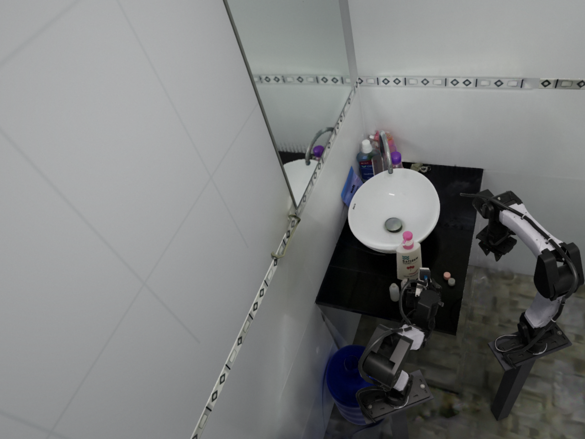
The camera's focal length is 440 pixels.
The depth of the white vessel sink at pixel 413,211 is 1.8 m.
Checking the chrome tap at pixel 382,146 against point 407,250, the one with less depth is point 407,250.
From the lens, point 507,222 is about 1.2 m away.
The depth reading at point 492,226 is 1.3 m.
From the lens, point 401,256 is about 1.5 m away.
